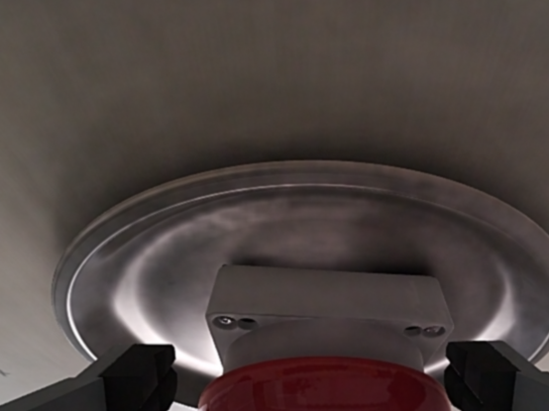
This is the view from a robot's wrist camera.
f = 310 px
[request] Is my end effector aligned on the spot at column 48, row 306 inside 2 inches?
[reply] no
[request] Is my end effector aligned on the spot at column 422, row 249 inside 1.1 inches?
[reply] no
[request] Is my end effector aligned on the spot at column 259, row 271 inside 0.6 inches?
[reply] no
